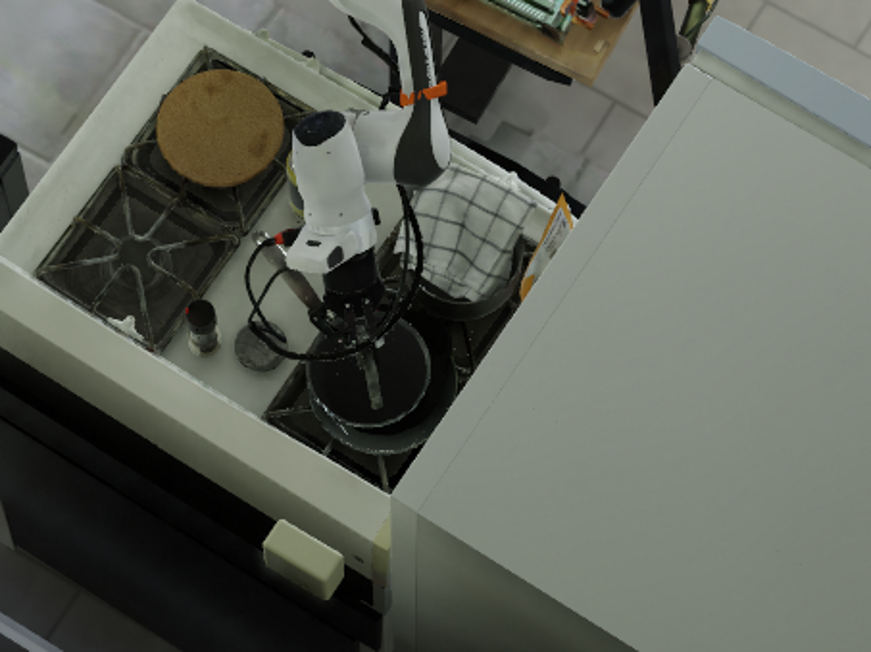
Input: Before the grasp: does the cork mat at column 214, row 108 fit within a 0.1 m grip aperture?
Output: No
Input: How far back from the lens is the cork mat at column 214, row 108? In meters, please. A rough figure will do.
Output: 4.7 m
